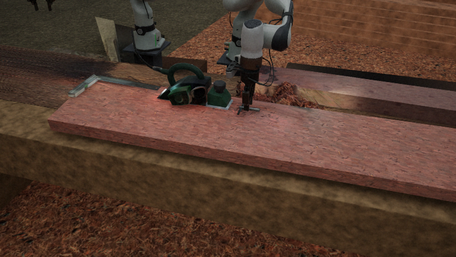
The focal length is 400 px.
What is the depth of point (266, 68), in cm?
208.1
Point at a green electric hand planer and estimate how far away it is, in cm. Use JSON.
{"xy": [213, 98], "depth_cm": 169.5}
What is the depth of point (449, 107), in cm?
176.0
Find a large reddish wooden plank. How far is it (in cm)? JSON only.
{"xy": [402, 162], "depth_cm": 140.4}
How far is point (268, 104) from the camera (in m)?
1.75
